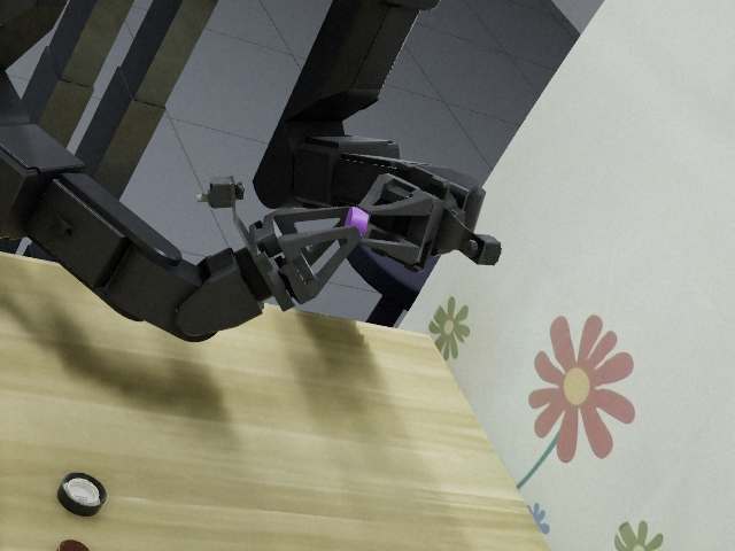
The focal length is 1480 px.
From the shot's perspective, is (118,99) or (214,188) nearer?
(214,188)

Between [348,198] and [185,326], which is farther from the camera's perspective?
[348,198]

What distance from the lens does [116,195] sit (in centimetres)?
183.0

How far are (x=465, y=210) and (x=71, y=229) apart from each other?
0.417 metres

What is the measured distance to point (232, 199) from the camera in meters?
1.431

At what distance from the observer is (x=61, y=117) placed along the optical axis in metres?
1.729

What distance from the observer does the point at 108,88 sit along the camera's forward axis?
5.940 feet

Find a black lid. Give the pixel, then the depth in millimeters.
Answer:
(61, 491), 1341 millimeters

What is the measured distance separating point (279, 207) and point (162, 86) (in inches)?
8.23

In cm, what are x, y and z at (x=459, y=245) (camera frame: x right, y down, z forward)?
(9.5, -3.1, 152.0)

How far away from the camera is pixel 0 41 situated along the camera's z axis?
1.487 meters

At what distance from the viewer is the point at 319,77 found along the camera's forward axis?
1739 millimetres

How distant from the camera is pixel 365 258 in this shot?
2.669 metres

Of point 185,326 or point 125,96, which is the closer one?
point 185,326

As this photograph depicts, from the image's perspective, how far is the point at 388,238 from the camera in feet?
4.981

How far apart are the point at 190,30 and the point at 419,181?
1.216ft

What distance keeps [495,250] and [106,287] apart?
39.1cm

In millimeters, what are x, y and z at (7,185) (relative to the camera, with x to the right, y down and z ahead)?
(-352, -88, 1447)
